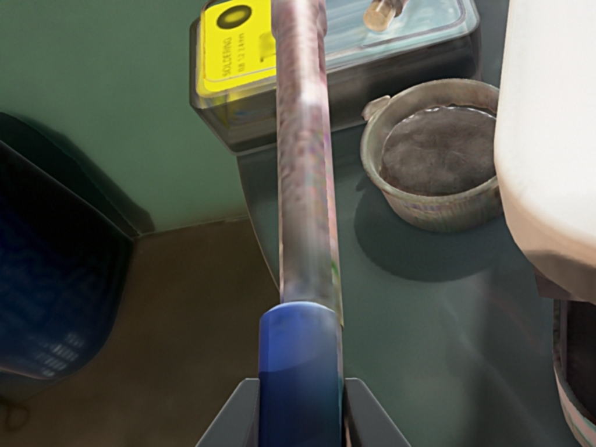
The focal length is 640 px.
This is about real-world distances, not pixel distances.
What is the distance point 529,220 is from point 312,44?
6.7cm

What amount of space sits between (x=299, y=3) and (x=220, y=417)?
106 mm

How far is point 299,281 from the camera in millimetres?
126

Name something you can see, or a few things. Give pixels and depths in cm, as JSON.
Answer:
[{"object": "screwdriver", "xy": [304, 384], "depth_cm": 11.3}]

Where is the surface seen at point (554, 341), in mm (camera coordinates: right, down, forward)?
(89, 41, 224)

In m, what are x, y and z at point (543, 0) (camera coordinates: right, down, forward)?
(0.063, -0.057, 0.164)

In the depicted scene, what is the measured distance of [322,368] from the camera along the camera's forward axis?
0.115 metres

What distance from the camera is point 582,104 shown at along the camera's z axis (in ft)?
0.448

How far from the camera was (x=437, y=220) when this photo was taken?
314 millimetres

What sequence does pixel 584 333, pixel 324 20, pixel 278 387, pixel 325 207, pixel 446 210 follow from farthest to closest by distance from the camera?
1. pixel 446 210
2. pixel 584 333
3. pixel 324 20
4. pixel 325 207
5. pixel 278 387

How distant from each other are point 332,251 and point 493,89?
22.4 cm

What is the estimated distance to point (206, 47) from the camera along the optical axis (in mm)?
386

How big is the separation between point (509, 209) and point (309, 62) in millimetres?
58

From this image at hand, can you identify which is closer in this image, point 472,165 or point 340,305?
point 340,305

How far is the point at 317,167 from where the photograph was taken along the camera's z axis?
5.46 inches

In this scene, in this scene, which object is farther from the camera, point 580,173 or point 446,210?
point 446,210

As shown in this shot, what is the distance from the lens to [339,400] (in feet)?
0.378

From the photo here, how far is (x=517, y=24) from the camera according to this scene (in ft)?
0.531
